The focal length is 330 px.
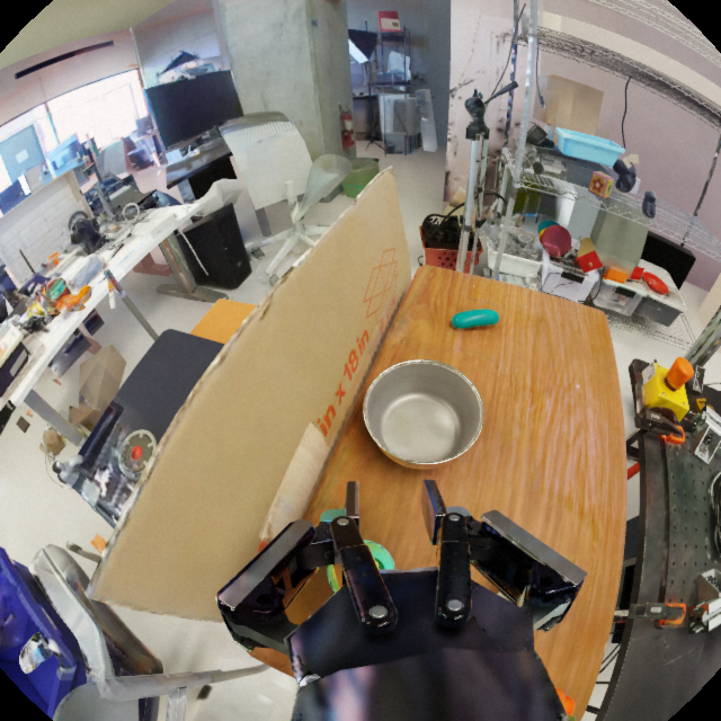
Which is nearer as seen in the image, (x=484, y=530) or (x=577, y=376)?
(x=484, y=530)

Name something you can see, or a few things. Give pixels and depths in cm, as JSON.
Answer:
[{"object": "yellow emergency stop box", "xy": [667, 390], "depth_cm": 33.0}, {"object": "white swivel chair", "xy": [283, 162], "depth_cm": 154.0}, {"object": "silver metal bowl", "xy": [428, 430], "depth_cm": 34.2}, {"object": "grey chair", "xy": [132, 651], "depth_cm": 33.3}, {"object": "folded tripod", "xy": [473, 108], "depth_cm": 88.5}, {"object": "clamp", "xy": [623, 614], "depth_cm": 20.7}]

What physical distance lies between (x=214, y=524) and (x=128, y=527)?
7.7 cm

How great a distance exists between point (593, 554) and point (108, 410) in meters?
0.799

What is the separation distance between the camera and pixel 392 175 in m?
0.459

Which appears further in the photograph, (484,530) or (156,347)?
(156,347)

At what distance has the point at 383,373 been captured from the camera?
337 mm

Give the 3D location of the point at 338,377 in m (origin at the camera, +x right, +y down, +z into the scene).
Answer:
(-0.025, 0.020, 0.377)

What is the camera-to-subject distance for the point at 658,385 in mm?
337

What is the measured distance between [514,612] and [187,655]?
1.221 meters

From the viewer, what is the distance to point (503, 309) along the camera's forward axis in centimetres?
46.1

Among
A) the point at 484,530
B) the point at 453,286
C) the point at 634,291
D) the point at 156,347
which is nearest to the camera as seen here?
the point at 484,530

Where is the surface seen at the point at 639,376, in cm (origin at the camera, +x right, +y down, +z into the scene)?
(47.8, 2.8, 41.5)

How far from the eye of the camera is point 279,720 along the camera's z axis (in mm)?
526

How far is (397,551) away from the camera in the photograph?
0.266 meters

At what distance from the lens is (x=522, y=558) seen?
106mm

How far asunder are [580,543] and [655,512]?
175mm

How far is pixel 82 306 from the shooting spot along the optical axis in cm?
82.5
